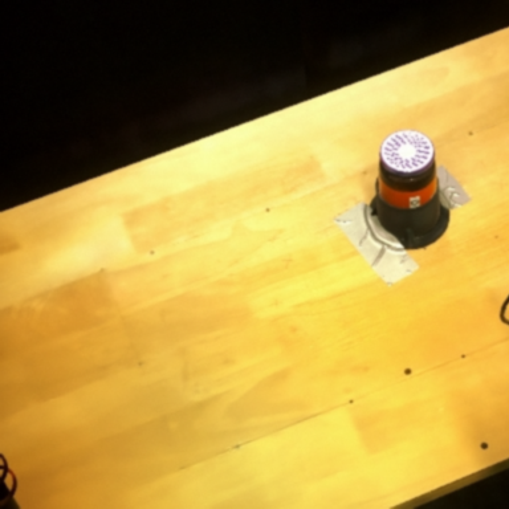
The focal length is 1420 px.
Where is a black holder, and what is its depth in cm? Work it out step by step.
Pixel: (416, 223)
Endpoints: (371, 212), (449, 212)
Span in the image = 449 − 371 = 78 px
Real span ≈ 10.0 cm
Distance = focal length × real span / span in the image = 1420 × 10.0 / 78 = 182.1 cm
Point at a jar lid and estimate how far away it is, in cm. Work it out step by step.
Pixel: (404, 147)
Endpoints: (379, 153), (434, 153)
Span in the image = 434 − 379 = 55 px
Real span ≈ 6.7 cm
Distance = focal length × real span / span in the image = 1420 × 6.7 / 55 = 173.0 cm
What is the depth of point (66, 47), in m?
2.055
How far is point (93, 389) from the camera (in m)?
1.711
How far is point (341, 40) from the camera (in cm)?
232.3
